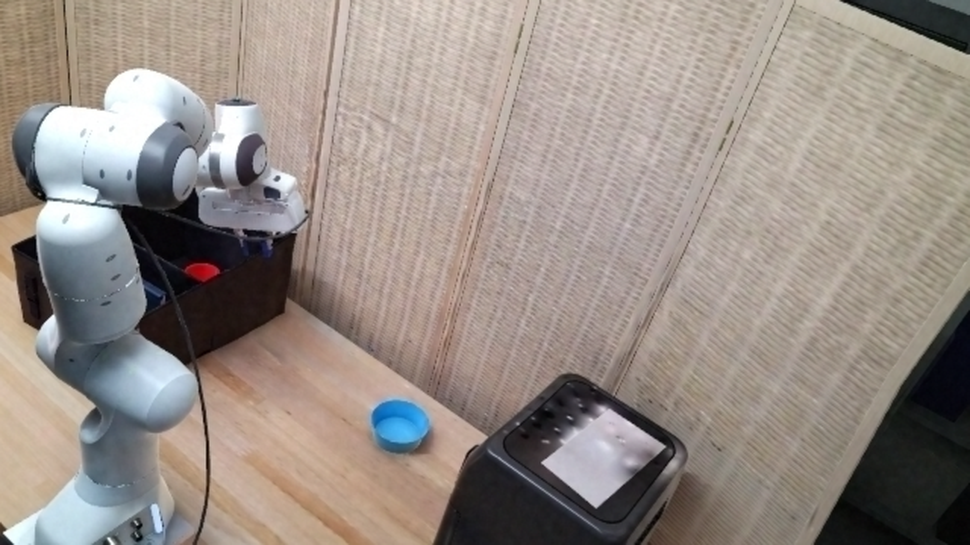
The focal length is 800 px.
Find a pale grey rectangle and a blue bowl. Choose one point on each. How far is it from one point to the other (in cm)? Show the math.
Pale grey rectangle: pixel (620, 448), depth ~ 128.8 cm
Blue bowl: pixel (391, 421), depth ~ 165.8 cm
Offset across the image ~ 41.3 cm
Depth offset = 165.8 - 128.8 = 37.0 cm
Total distance = sqrt(offset across the image**2 + depth offset**2) = sqrt(41.3**2 + 37.0**2) = 55.4 cm
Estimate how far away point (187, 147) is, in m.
0.983
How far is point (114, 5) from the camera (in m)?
1.832
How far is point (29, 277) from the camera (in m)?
1.553
